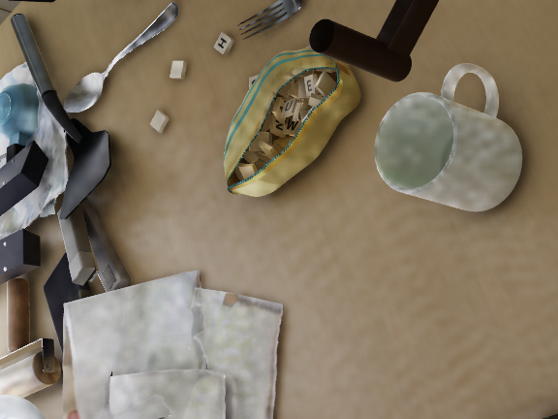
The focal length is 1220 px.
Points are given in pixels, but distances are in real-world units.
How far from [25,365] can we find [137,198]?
0.748ft

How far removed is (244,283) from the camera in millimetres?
1208

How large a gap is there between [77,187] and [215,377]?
0.994 feet

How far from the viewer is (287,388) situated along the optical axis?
1147 millimetres

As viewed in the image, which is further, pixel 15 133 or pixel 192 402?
pixel 15 133

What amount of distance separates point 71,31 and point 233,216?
39.3cm

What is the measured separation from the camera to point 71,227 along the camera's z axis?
4.426ft

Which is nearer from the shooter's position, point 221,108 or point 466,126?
point 466,126

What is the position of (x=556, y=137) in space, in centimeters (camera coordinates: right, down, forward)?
(22.4, -5.8, 99.2)

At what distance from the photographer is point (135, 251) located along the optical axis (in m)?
1.331

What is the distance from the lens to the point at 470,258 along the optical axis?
1030mm

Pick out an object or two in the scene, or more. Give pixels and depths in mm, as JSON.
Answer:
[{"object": "dark block", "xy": [7, 252], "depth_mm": 1416}, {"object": "white mug", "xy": [484, 163], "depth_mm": 966}, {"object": "black spatula", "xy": [98, 158], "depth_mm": 1365}, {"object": "spoon", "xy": [75, 101], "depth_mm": 1432}, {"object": "roller", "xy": [37, 373], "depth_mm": 1358}]

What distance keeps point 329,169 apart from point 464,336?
8.77 inches

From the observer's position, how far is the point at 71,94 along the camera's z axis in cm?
143.5

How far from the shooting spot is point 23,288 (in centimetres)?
143.6

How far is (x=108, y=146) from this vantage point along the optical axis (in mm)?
1352

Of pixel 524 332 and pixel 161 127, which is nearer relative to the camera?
pixel 524 332

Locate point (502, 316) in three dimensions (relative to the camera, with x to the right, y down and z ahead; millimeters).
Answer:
(182, 87, 1000)
